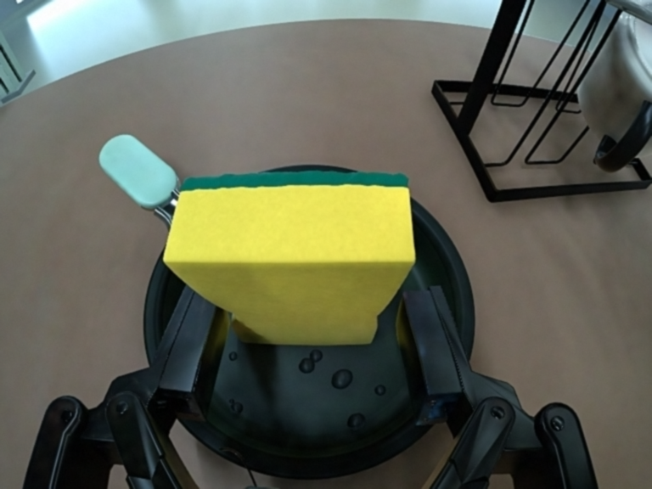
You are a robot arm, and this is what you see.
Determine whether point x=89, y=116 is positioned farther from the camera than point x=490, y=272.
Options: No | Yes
Yes

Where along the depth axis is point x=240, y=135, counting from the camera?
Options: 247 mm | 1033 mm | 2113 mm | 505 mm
247 mm

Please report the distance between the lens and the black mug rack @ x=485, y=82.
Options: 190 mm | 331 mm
190 mm

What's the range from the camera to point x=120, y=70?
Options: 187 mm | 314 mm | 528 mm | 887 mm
314 mm

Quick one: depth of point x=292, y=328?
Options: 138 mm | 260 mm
138 mm

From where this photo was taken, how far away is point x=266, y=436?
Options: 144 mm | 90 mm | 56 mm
144 mm

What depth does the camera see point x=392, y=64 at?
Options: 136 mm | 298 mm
298 mm

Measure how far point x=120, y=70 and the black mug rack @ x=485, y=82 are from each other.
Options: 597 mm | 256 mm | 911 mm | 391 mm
391 mm

